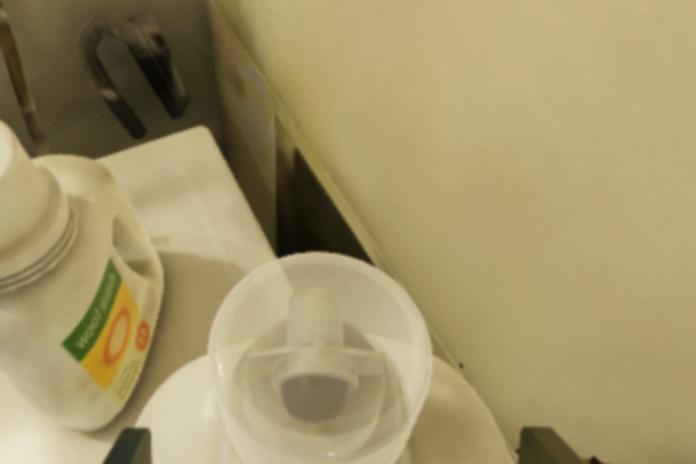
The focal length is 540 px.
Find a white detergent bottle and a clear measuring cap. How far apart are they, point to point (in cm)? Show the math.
White detergent bottle: at (78, 369), depth: about 31.8 cm
Clear measuring cap: at (362, 369), depth: about 14.1 cm
Gap across the image: about 14.8 cm
Depth gap = 31.8 - 14.1 = 17.7 cm
Total distance = sqrt(gap across the image^2 + depth gap^2) = sqrt(14.8^2 + 17.7^2) = 23.1 cm
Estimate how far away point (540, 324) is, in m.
0.33
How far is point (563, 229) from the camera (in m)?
0.28
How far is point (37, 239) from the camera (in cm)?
24.9
